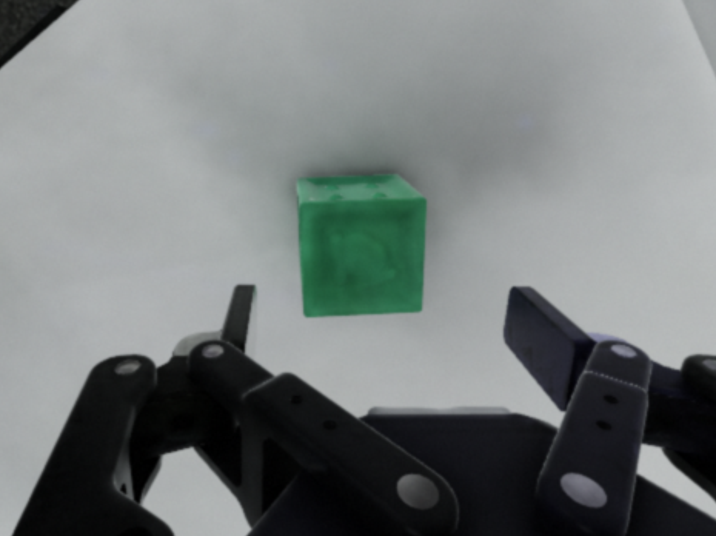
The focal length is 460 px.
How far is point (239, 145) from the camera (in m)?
0.240
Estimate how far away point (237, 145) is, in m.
0.239
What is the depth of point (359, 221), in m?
0.199
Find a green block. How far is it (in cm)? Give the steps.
Location: (379, 270)
Edge pixels: (299, 247), (424, 242)
Apparent size = √((424 − 299)² + (247 − 242)²) = 125 px
Real size ≈ 5.5 cm
Depth = focal length × real size ÷ apparent size = 460 × 5.5 ÷ 125 = 20.2 cm
